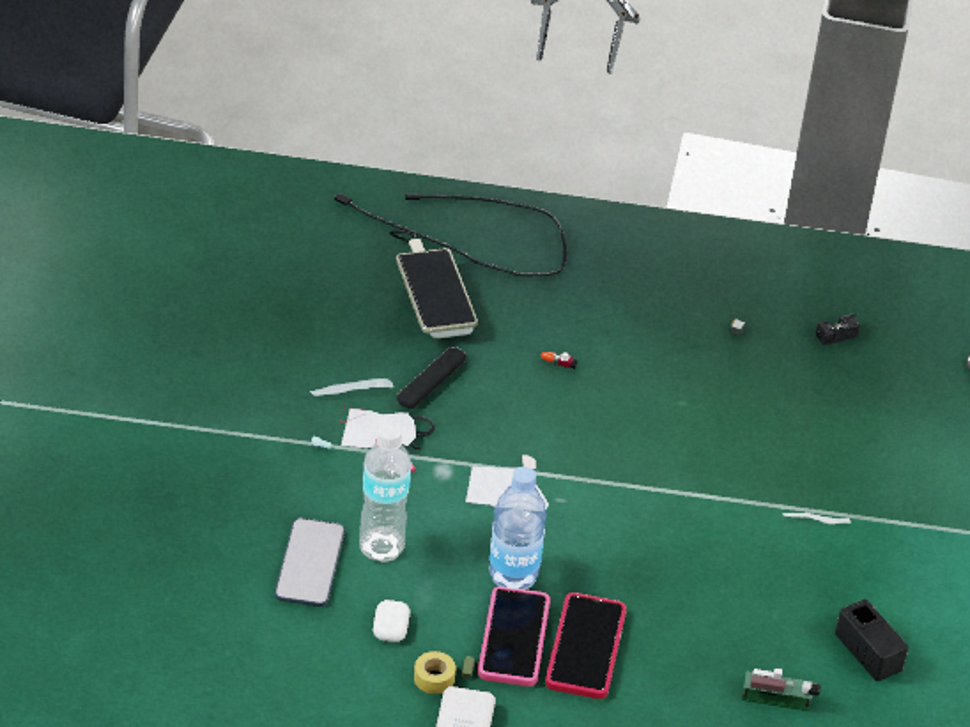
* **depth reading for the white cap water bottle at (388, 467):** 4.15 m
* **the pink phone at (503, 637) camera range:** 4.18 m
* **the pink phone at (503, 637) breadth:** 0.08 m
